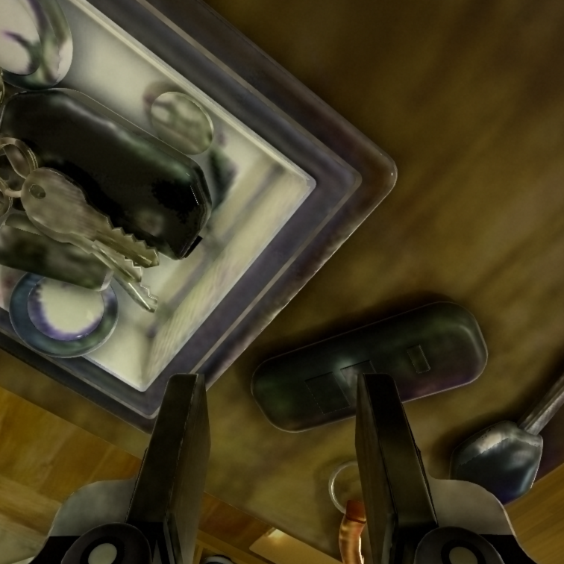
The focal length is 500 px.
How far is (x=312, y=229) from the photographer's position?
15.1 cm

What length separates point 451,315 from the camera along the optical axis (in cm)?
17.6

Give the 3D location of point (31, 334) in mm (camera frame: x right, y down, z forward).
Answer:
(-87, 18, 171)

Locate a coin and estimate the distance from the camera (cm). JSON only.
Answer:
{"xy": [181, 111], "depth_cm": 15.1}

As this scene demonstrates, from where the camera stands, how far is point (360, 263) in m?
0.183

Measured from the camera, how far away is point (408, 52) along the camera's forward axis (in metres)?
0.148

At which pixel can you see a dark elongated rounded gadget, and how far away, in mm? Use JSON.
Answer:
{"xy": [456, 359], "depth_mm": 182}

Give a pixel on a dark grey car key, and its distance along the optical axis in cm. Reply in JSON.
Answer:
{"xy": [512, 471], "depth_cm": 20.7}

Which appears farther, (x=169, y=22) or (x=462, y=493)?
(x=169, y=22)

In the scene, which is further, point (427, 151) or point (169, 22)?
point (427, 151)

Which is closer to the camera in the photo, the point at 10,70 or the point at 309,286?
the point at 10,70

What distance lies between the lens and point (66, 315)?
17.6cm

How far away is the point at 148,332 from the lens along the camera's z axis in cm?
20.2

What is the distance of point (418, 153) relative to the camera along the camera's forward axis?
0.162m

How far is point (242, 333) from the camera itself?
0.562 feet

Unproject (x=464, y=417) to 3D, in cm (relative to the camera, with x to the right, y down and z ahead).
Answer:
(7.8, 5.8, 21.2)

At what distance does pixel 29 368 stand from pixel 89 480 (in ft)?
4.582

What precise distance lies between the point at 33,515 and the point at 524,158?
1797mm

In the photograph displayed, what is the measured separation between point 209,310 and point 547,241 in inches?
4.68
